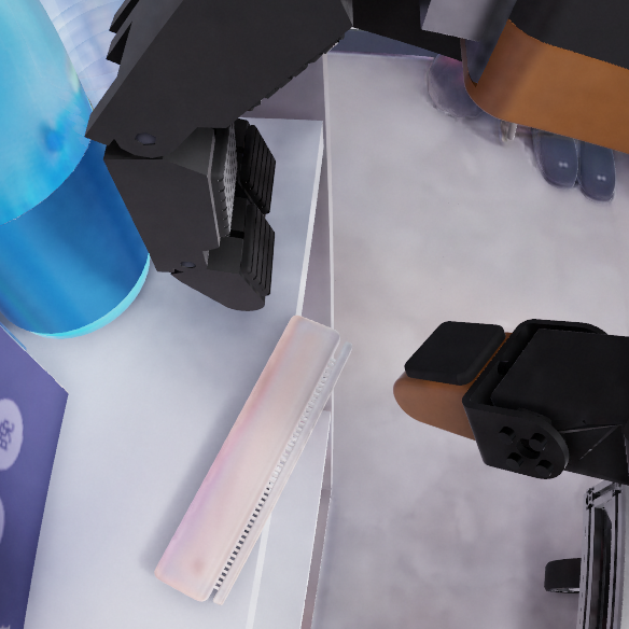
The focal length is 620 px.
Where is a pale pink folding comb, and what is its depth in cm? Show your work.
Location: (283, 405)
Edge pixels: (185, 594), (327, 327)
Size in the image = √((327 − 185)² + (594 − 327)²) = 302 px
Physical size ≈ 9.8 cm
Depth = focal length × physical size / size in the image = 620 × 9.8 / 302 = 20.1 cm
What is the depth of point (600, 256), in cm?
115.8
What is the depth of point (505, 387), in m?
0.133
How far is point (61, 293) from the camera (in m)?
0.196
